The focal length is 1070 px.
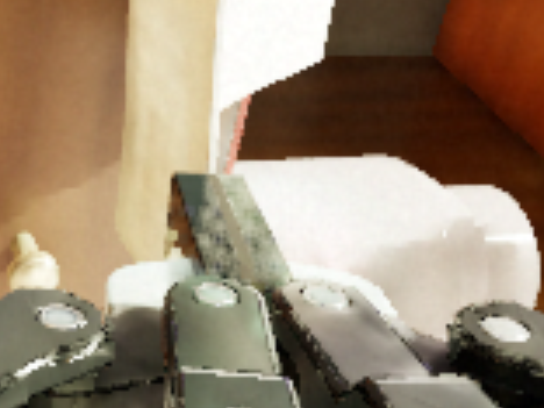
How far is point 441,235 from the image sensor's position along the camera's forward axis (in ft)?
1.35

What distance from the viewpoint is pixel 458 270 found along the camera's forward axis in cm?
41.4

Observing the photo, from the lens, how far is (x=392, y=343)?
12.1cm

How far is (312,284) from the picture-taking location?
0.431 ft

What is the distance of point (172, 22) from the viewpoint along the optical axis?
17.3cm

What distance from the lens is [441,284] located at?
0.41m

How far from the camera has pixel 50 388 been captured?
11.1cm

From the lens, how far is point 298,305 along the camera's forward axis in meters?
0.13

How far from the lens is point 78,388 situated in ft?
0.38
